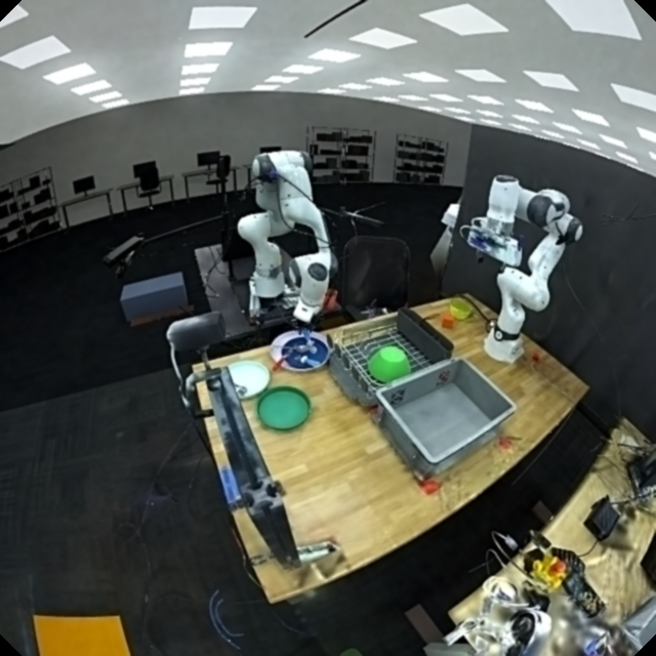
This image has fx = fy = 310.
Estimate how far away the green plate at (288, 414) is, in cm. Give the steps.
True span ~ 18.6 cm
Edges: (255, 408), (311, 408)
Span in pixels = 311 - 255 = 56 px
Distance = focal length * true span / span in pixels = 310 * 18.6 / 56 = 103.0 cm
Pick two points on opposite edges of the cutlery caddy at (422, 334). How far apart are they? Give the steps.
True span ~ 10.2 cm
Edges: (413, 344), (431, 325)
Span in pixels = sqrt((431 - 413)**2 + (344 - 325)**2) = 26 px
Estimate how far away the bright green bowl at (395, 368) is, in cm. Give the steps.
True span ~ 14.2 cm
Edges: (369, 372), (406, 356)
Span in pixels = sqrt((406 - 369)**2 + (372 - 356)**2) = 40 px
Distance = focal length * true span / span in pixels = 310 * 14.2 / 40 = 110.0 cm
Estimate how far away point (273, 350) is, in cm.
123.1
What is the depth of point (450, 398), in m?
1.05
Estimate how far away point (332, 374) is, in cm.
111.6
